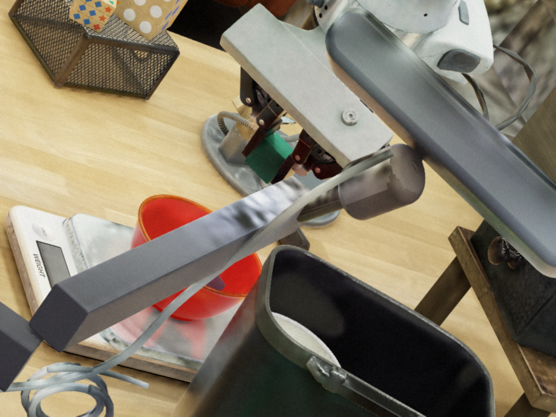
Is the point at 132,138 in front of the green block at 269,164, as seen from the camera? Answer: No.
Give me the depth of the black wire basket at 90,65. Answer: 1.87 meters.
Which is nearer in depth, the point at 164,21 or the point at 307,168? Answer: The point at 307,168.
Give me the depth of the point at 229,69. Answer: 2.10 meters.
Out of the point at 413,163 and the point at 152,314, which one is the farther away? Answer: The point at 152,314.
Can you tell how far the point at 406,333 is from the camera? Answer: 1.55 meters.
